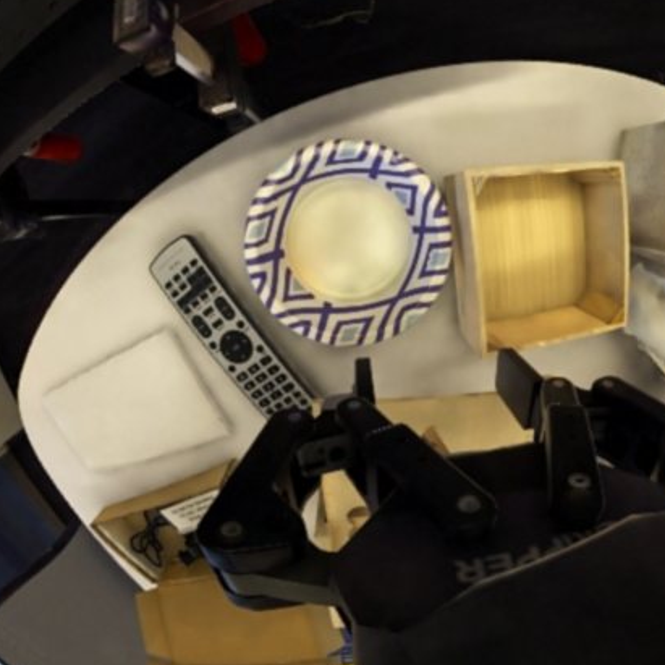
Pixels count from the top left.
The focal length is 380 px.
Operator: What's the distance to the small wooden box at (549, 285) from the camera position?
Robot: ~28.9 centimeters
Operator: between the spot at pixel (350, 424) and the spot at pixel (478, 340) which is further from camera
Robot: The spot at pixel (478, 340)
Operator: What distance separates the spot at pixel (448, 241) from the camera?
Robot: ~25.1 centimeters
Operator: Please tell me the depth of the patterned paper plate at (347, 243) as seen from the camera.
Robot: ~28.9 centimeters
Operator: Depth-wise, which is further back, the spot at pixel (332, 466) or the spot at pixel (418, 262)?
Robot: The spot at pixel (418, 262)
Operator: For the log: distance between the patterned paper plate at (347, 243) and the small wooden box at (549, 285)?
Robot: ~18.1 centimeters
Operator: Measure the straight-line distance from the spot at pixel (494, 141) to the spot at pixel (314, 316).
Robot: ~20.3 centimeters
